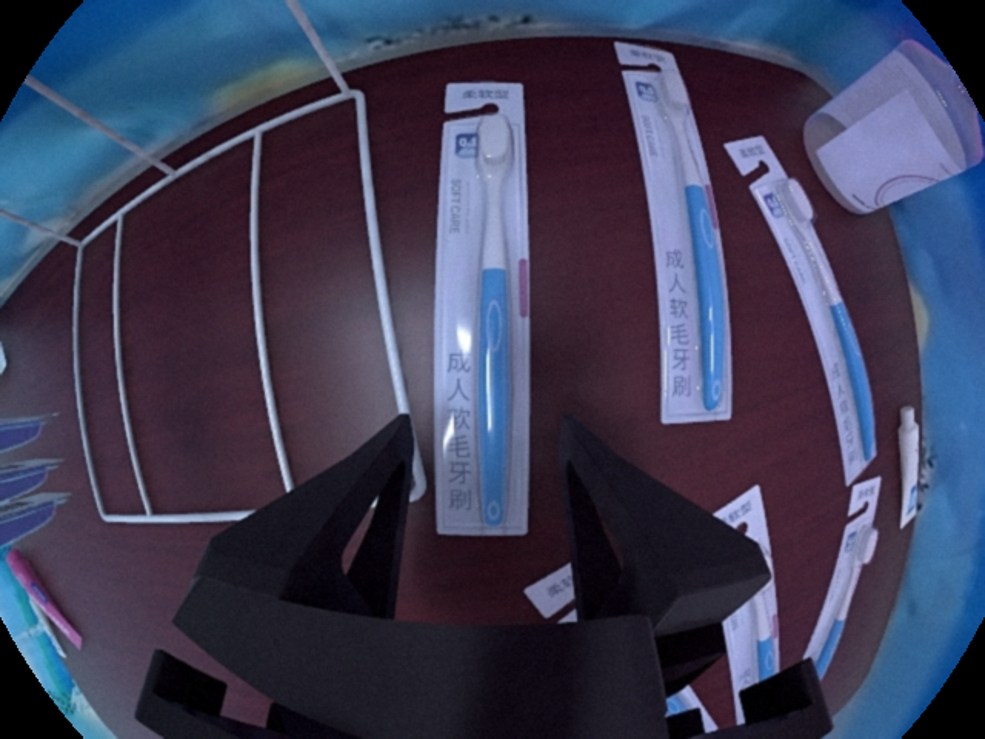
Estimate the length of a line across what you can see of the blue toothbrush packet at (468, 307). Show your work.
True size ≈ 3.9 cm
Opposite edges: (435, 307), (529, 307)
Apparent size = 529 − 435 = 94 px
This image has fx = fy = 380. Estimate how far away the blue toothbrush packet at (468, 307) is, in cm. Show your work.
Distance from the camera = focal length × true size ÷ apparent size = 380 × 3.9 ÷ 94 = 15.8 cm
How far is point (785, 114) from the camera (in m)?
0.164
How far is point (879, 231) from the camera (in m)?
0.164
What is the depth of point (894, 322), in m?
0.163
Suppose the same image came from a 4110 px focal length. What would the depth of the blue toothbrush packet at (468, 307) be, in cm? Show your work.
Distance from the camera = focal length × true size ÷ apparent size = 4110 × 3.9 ÷ 94 = 170.5 cm
